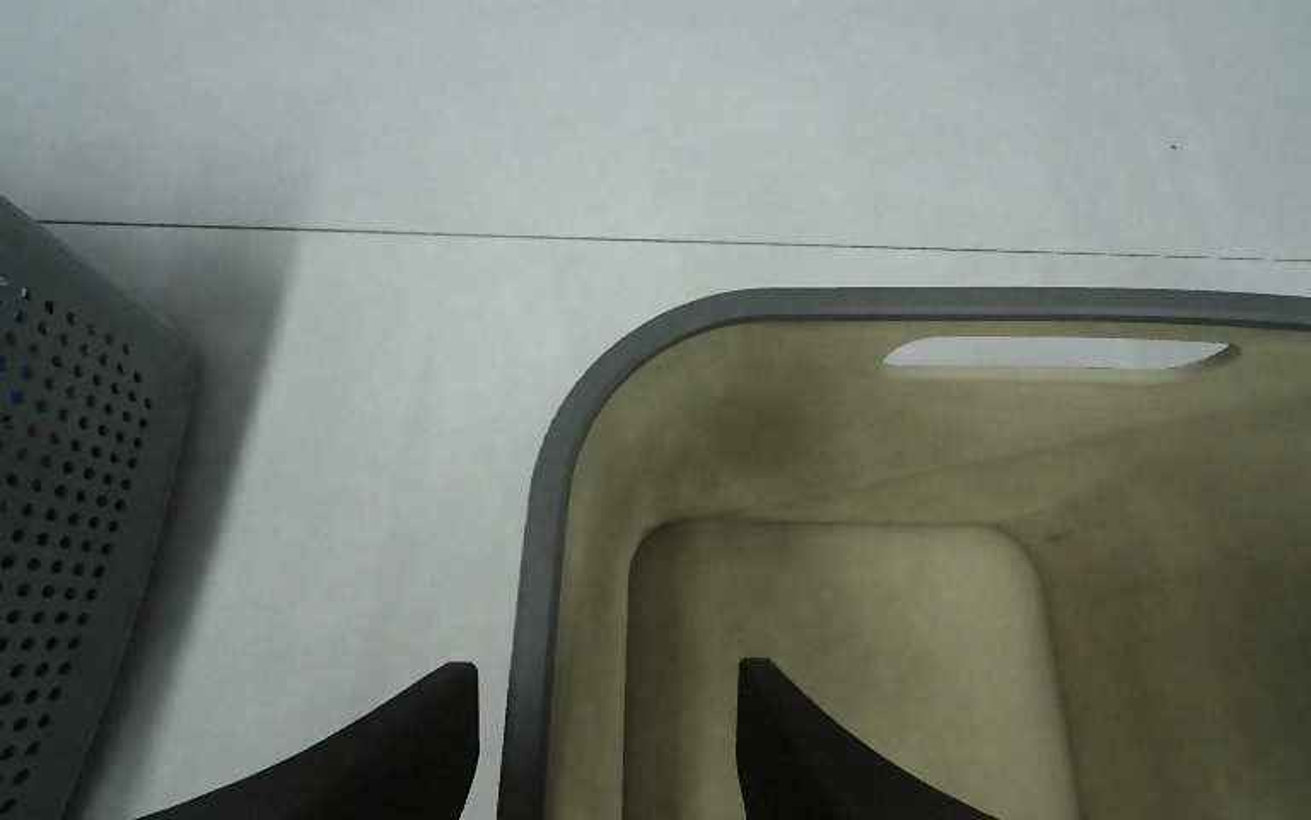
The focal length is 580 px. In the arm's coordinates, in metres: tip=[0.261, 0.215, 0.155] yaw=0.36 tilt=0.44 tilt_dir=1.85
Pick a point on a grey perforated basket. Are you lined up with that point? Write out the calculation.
Grey perforated basket: at (127, 578)
Where the gripper would land: (621, 659)
Gap right in the picture ≈ -0.241 m
Gap up in the picture ≈ 0.035 m
Picture right, in the arm's axes = (cos(yaw), sin(yaw)) = (cos(0.36), sin(0.36)) = (0.936, 0.352)
Picture up, in the arm's axes = (-sin(yaw), cos(yaw)) = (-0.352, 0.936)
Move = gap right × picture right + gap up × picture up = -0.241 × (0.936, 0.352) + 0.035 × (-0.352, 0.936) = (-0.238, -0.052) m
Target = tip + move = (0.261, 0.215) + (-0.238, -0.052) = (0.023, 0.163) m
Distance to move = √((-0.238)² + (-0.052)²) = 0.244 m
Lined up (within 0.02 m)? 0.244 ≥ 0.02, so no
